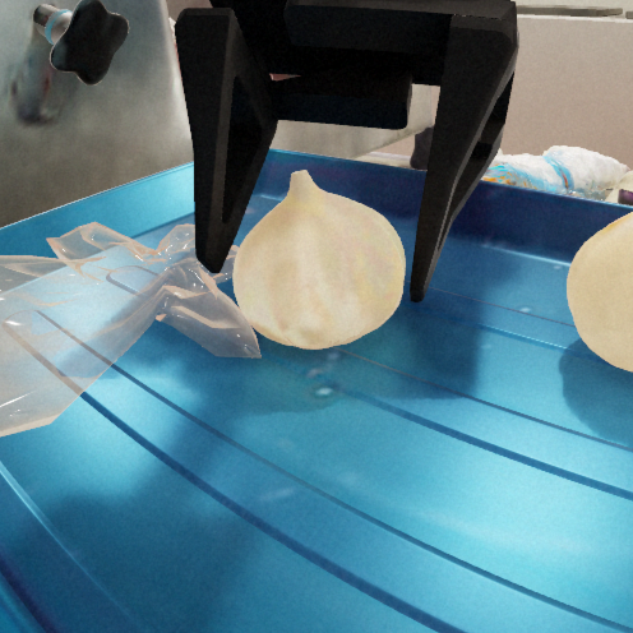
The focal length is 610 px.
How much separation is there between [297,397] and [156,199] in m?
0.152

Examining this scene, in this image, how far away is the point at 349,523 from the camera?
0.110 m

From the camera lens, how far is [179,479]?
4.88 inches

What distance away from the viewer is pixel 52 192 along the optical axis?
314 millimetres

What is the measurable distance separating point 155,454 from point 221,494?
2.1cm

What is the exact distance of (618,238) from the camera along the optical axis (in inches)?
5.13

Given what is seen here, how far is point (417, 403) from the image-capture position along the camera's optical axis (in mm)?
139

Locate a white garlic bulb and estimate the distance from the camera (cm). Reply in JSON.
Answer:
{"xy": [309, 249], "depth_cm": 14.7}

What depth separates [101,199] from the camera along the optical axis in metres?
0.252

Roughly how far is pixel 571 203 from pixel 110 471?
0.571ft

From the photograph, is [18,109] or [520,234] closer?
[520,234]

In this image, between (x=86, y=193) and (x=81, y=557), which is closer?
(x=81, y=557)

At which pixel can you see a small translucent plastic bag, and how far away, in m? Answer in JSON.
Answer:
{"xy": [61, 310], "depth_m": 0.174}

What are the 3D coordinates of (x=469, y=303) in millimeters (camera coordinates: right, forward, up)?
(45, 177, 3)

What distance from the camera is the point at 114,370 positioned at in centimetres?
16.0

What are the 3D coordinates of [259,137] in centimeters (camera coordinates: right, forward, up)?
(-2.1, 21.4, 6.4)

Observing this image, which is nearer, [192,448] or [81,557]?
[81,557]

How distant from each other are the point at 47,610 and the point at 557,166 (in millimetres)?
505

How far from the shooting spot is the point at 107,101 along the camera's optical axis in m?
0.331
